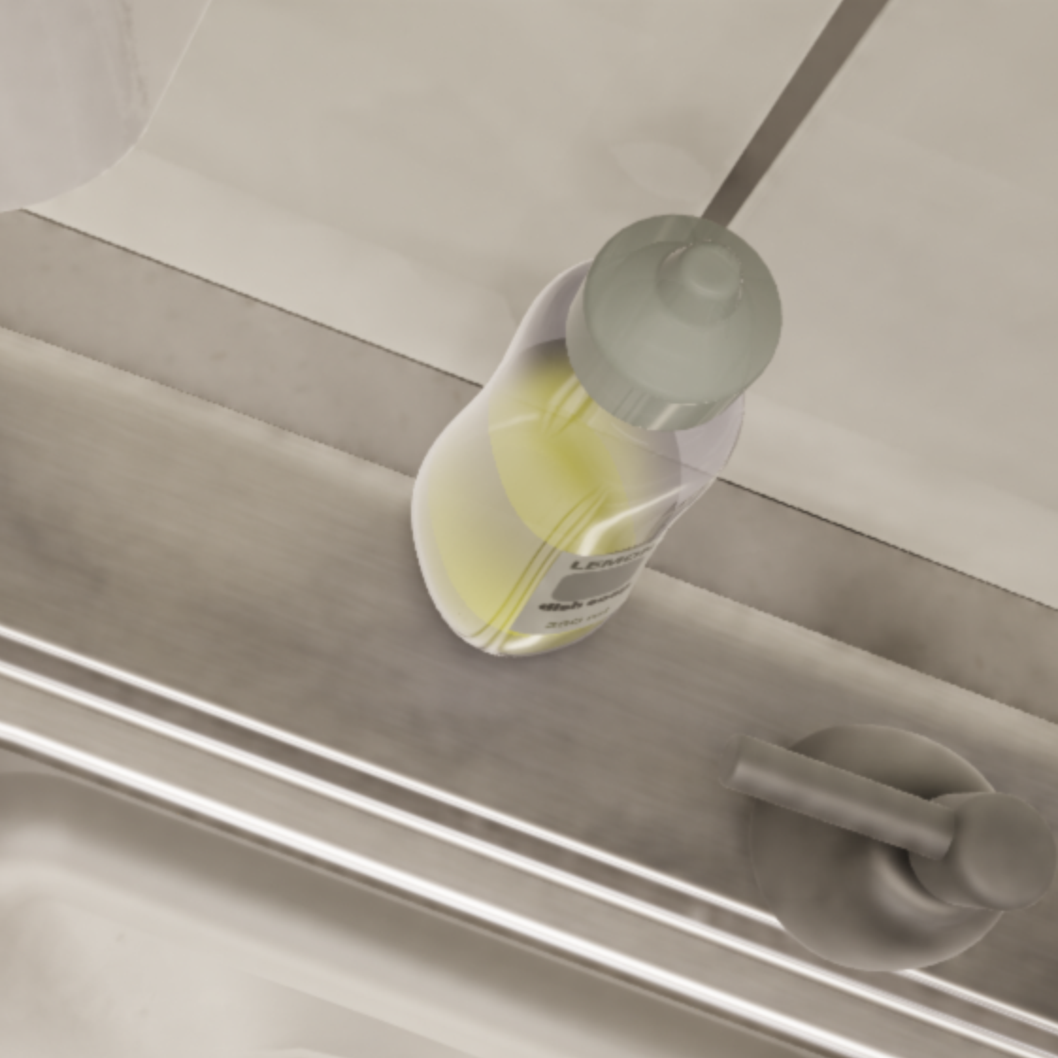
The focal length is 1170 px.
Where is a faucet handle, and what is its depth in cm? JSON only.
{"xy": [958, 836], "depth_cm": 23.7}
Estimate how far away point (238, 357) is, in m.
0.318
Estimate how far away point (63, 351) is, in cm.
31.1
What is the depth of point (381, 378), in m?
0.321
